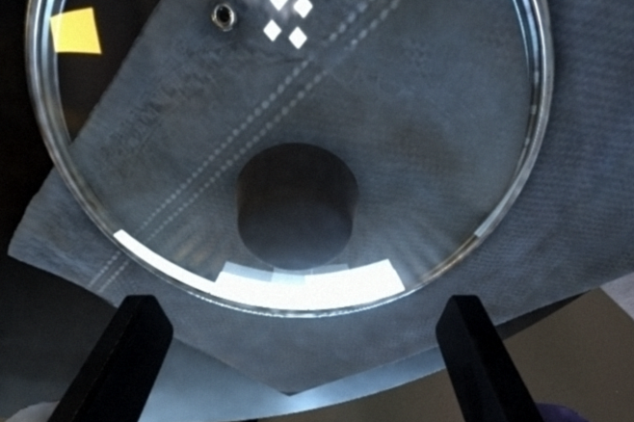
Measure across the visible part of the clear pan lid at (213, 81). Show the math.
Actual size ≈ 24.3 cm
Edges: (27, 81), (553, 81)
Size in pixels = 553 - 27 = 526 px
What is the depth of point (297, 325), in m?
0.260
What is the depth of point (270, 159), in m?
0.122
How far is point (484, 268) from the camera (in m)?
0.218
